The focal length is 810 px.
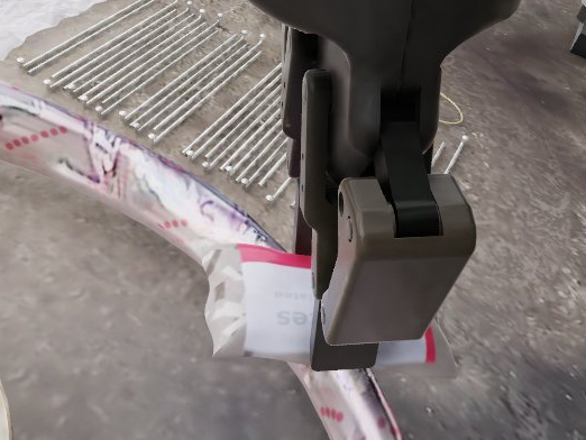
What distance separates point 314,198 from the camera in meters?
0.219

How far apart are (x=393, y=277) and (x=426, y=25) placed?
0.184 ft

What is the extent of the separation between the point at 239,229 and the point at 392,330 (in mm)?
174

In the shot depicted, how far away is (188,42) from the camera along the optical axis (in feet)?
1.937

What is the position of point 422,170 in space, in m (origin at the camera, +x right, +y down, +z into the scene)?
(0.029, -0.011, 0.183)

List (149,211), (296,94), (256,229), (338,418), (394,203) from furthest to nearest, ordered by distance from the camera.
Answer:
1. (149,211)
2. (256,229)
3. (338,418)
4. (296,94)
5. (394,203)

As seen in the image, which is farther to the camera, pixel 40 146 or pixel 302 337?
pixel 40 146

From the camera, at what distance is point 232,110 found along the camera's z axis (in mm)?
543

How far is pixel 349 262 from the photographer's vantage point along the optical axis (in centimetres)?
18.1

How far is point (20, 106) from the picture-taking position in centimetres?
39.7

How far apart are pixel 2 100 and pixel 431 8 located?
11.09 inches

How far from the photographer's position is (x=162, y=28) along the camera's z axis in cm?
59.5

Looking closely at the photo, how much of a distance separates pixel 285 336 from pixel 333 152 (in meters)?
0.080

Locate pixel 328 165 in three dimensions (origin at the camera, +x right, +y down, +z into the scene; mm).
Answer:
(10, -15, 219)

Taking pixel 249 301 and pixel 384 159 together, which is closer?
pixel 384 159

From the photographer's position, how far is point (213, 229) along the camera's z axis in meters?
0.385

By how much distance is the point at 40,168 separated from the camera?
419 millimetres

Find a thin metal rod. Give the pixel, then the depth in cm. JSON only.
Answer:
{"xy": [184, 94], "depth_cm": 53.8}
